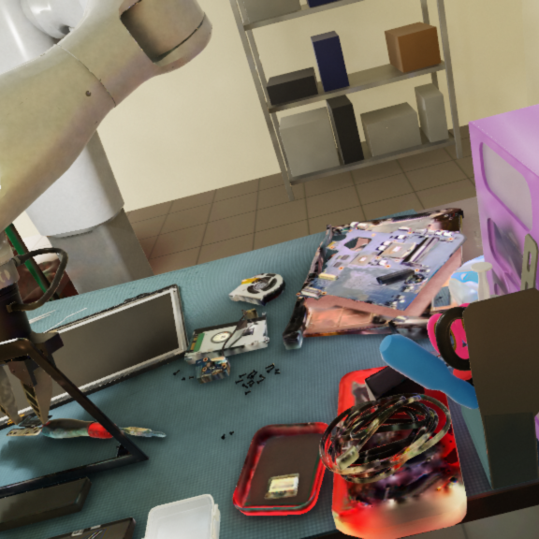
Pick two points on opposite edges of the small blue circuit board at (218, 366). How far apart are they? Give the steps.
True span: about 4.3 cm
Opposite edges: (196, 372), (230, 364)
Span in the image = sqrt((230 - 196)^2 + (372 - 364)^2) = 35 px
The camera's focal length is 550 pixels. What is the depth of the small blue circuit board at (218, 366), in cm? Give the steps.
Depth = focal length * true span / span in the image = 550 * 4.3 / 35 = 67.6 cm
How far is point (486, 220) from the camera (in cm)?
49.9
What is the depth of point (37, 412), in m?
0.613
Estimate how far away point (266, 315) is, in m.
0.794
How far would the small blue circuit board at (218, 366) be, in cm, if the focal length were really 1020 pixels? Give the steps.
Depth = focal length * true span / span in the image = 1020 * 4.3 / 35 = 125.3 cm
